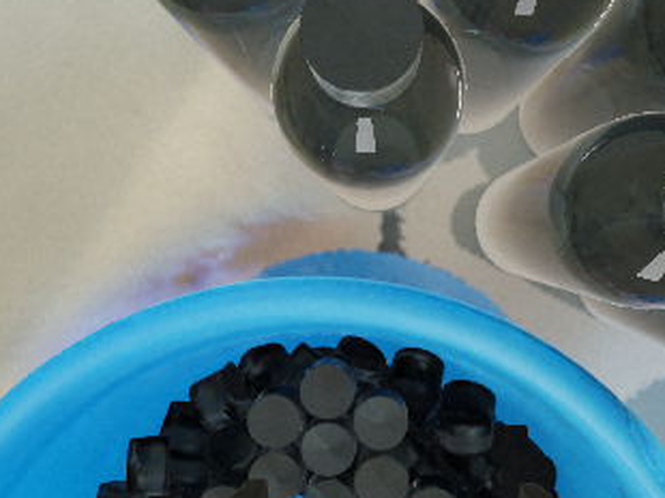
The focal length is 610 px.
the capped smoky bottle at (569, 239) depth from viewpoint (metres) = 0.181
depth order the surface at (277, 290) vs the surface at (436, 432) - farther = surface at (436, 432)
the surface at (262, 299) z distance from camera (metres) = 0.226
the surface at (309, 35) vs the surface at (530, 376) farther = surface at (530, 376)
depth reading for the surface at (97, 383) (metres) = 0.241
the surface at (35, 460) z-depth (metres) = 0.256
